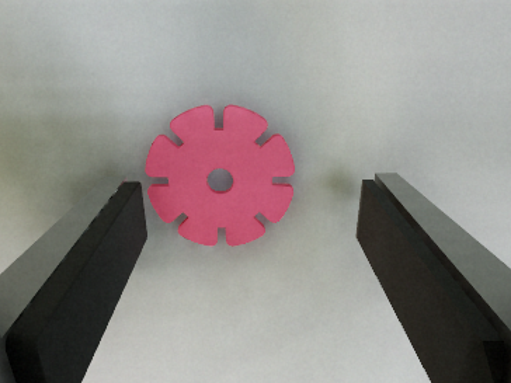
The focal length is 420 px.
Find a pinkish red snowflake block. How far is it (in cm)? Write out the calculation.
Location: (200, 205)
Endpoints: (148, 175), (290, 175)
Apparent span = 290 - 148 = 142 px
Physical span ~ 3.1 cm
Depth = focal length * physical span / apparent span = 420 * 3.1 / 142 = 9.2 cm
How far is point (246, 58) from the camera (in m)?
0.083
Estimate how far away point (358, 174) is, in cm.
9.3
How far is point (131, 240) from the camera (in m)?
0.073
